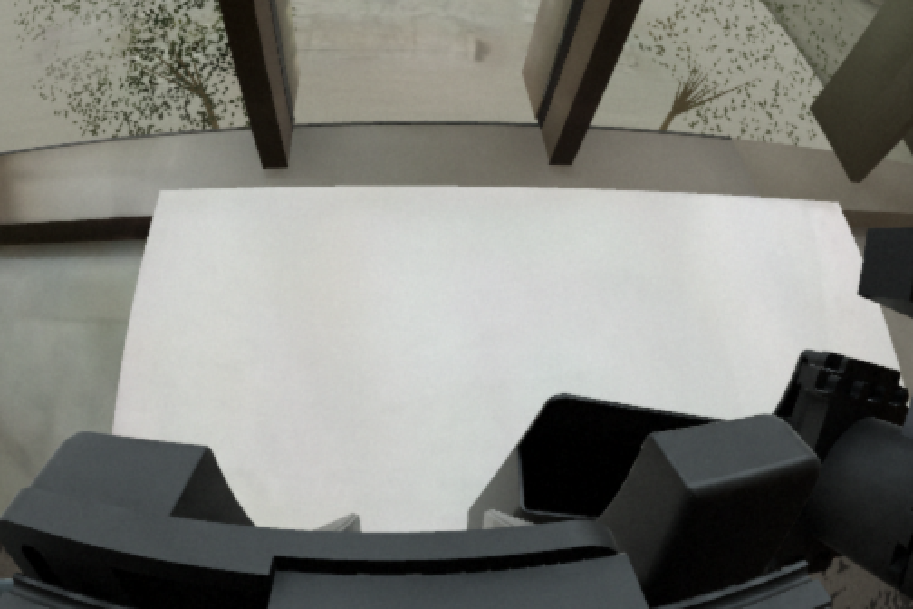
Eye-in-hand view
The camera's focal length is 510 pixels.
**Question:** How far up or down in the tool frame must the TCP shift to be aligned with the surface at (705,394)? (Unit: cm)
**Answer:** Down by 11.6 cm

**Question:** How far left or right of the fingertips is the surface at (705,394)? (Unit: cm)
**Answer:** Right by 24.8 cm

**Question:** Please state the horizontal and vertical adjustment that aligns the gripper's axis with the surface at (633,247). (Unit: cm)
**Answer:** Right by 20.6 cm and down by 2.0 cm

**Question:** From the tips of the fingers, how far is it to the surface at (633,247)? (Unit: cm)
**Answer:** 37.4 cm

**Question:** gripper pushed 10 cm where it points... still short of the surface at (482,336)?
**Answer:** Yes

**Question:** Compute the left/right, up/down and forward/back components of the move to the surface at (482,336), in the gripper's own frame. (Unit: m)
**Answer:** Right by 0.054 m, down by 0.068 m and forward by 0.243 m

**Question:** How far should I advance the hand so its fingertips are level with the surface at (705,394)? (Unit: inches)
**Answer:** 8.0 in

